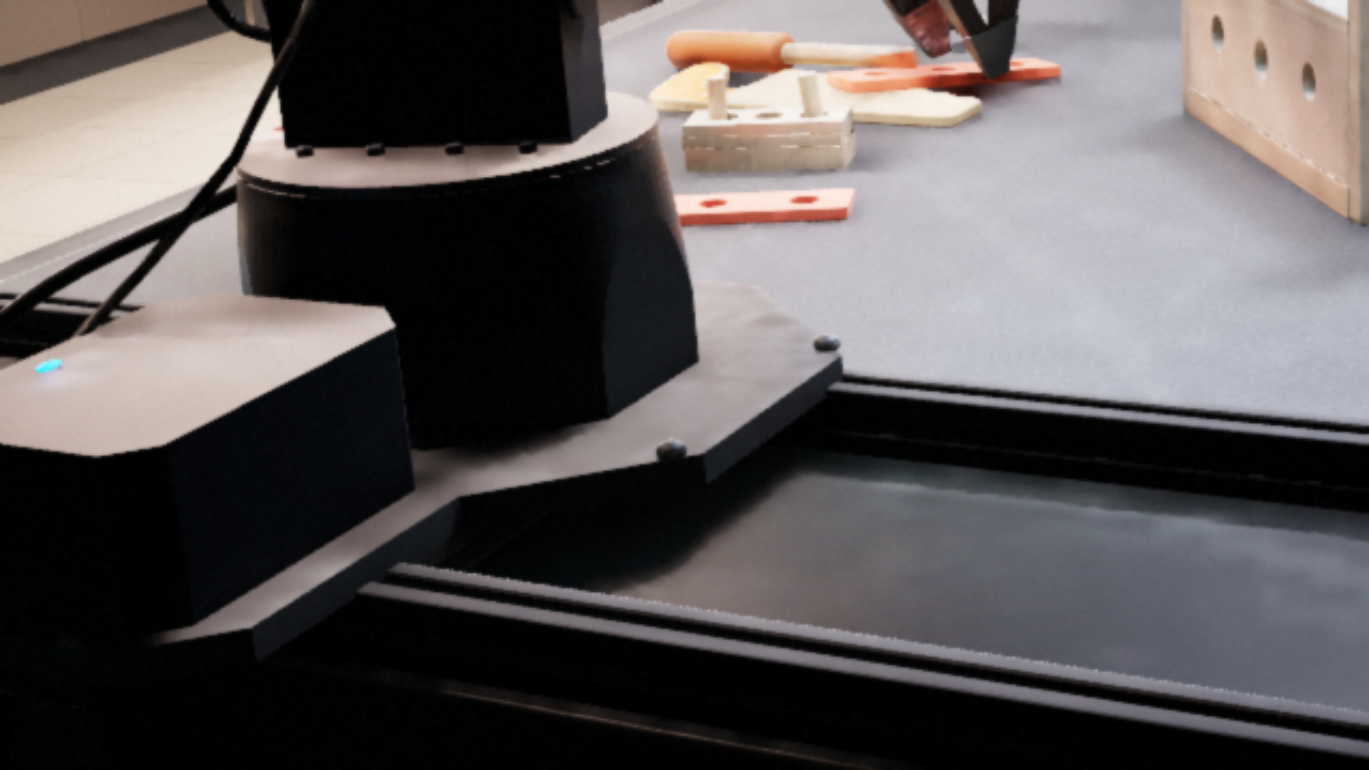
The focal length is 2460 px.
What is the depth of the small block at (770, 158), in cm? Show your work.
Real size ≈ 7.3 cm
Endpoints: (686, 168), (857, 148)
Size in pixels = √((857 - 686)² + (168 - 148)²) = 172 px
Depth = focal length · real size / size in pixels = 2460 · 7.3 / 172 = 104.4 cm
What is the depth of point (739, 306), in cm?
77.6
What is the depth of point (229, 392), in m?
0.590
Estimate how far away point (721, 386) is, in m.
0.704
